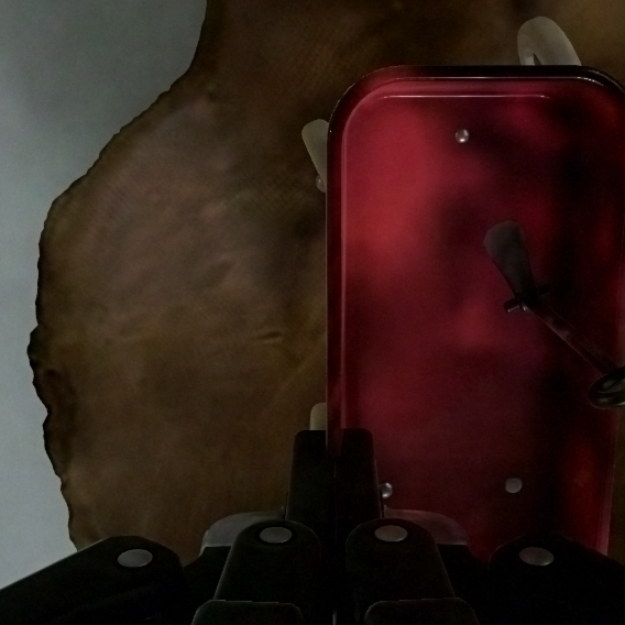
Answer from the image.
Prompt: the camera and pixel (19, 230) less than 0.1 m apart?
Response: no

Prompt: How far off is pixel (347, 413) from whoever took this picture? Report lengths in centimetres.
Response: 18.0 cm

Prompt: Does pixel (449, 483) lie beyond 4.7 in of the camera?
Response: yes

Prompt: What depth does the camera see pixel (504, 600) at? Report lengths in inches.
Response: 4.9 in

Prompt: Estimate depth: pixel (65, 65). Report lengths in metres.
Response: 0.234 m

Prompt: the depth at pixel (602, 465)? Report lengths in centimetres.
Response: 16.8 cm

